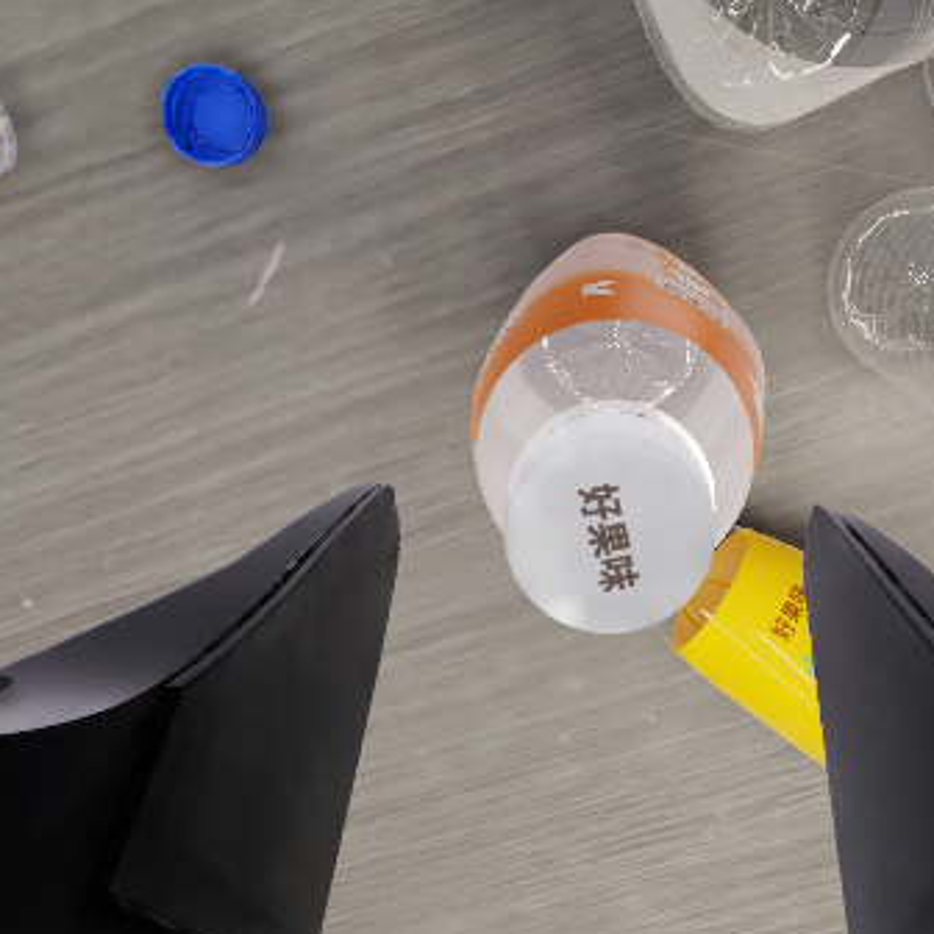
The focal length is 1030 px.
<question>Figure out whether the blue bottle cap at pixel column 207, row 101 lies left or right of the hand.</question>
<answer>left</answer>
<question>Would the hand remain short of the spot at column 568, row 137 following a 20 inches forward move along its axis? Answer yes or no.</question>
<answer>no</answer>
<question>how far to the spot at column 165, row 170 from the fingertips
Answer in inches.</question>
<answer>10.8 inches</answer>
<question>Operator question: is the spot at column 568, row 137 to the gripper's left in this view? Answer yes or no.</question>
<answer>yes</answer>
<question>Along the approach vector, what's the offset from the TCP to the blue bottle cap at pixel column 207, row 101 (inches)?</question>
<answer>8.3 inches</answer>
